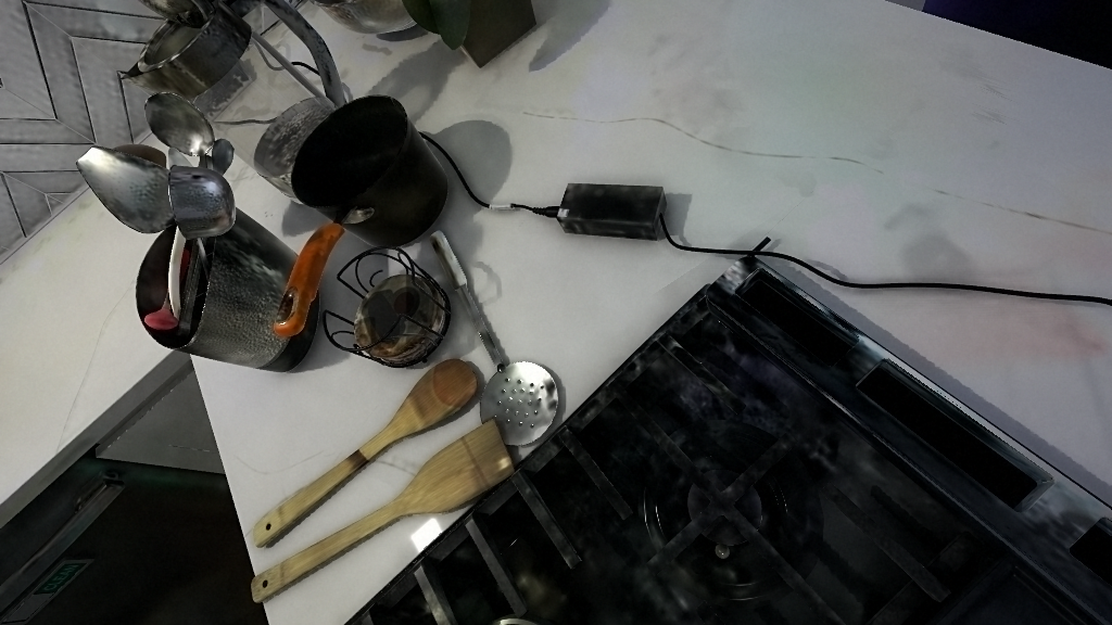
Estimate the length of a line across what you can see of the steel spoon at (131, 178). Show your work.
Actual size ≈ 7.5 cm
Edges: (116, 216), (140, 157)
Size in the image = √((140 - 116)² + (216 - 157)²) = 64 px
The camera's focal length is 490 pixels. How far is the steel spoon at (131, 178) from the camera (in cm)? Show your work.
Distance from the camera = focal length · actual size / size in the image = 490 · 7.5 / 64 = 57.4 cm
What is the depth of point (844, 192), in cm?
46.7
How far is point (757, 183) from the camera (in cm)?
50.3
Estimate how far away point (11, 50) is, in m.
0.87
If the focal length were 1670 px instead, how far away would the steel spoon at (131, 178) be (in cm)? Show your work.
Distance from the camera = focal length · actual size / size in the image = 1670 · 7.5 / 64 = 195.7 cm
